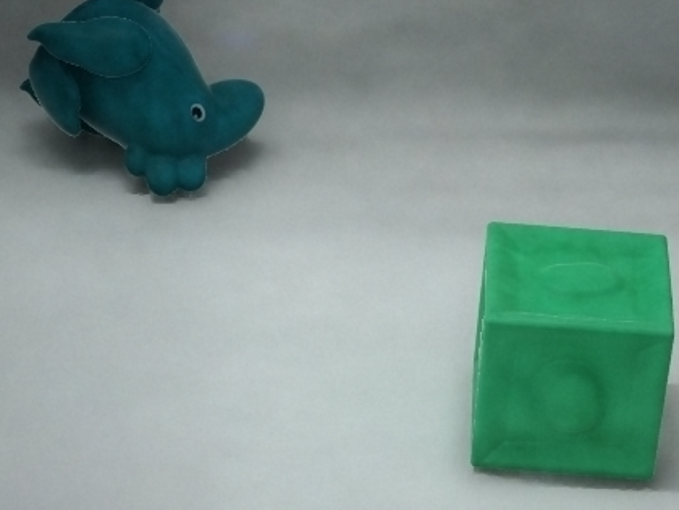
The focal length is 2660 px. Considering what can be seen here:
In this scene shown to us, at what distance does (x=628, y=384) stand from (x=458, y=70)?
250 millimetres

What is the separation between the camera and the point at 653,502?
0.778m

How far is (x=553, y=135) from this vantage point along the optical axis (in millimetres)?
956

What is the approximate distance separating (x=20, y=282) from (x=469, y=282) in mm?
146

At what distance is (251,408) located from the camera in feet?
2.649

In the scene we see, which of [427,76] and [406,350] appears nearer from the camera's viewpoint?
[406,350]

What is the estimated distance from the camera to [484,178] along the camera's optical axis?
3.045 feet

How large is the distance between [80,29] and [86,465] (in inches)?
7.12

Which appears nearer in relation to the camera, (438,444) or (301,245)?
(438,444)

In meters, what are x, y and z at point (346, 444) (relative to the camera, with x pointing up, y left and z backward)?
(-0.056, -0.002, -0.795)

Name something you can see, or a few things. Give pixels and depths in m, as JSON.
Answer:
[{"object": "green cube", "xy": [558, 357], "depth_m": 0.766}, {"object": "dark teal toy animal", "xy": [143, 62], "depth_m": 0.897}]

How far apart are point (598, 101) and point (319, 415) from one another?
226 mm

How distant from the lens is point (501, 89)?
0.982 meters

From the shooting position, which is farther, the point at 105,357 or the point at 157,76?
the point at 157,76

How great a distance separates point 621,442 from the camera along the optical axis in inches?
30.77

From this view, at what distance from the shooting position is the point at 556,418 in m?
0.775

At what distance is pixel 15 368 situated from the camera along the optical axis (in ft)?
2.686

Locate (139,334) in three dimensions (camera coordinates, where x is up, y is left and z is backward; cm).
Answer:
(-2.5, 6.3, -83.8)
